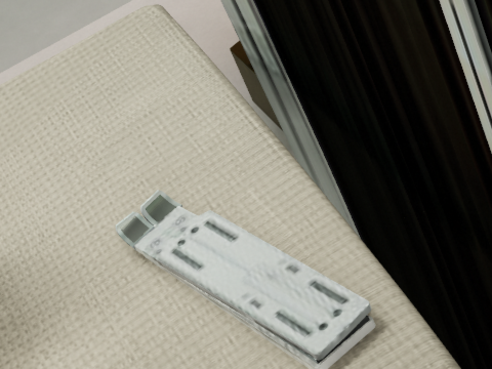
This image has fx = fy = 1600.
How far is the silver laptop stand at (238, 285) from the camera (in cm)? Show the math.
Real size: about 6.6 cm
Edges: (222, 310), (267, 242)
Size in pixels = sqrt((267 - 222)^2 + (310 - 242)^2) = 82 px
Distance from the camera = focal length * real size / size in pixels = 1600 * 6.6 / 82 = 128.8 cm
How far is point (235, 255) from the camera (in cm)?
128.9
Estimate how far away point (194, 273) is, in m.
1.293
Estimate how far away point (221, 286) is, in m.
1.268
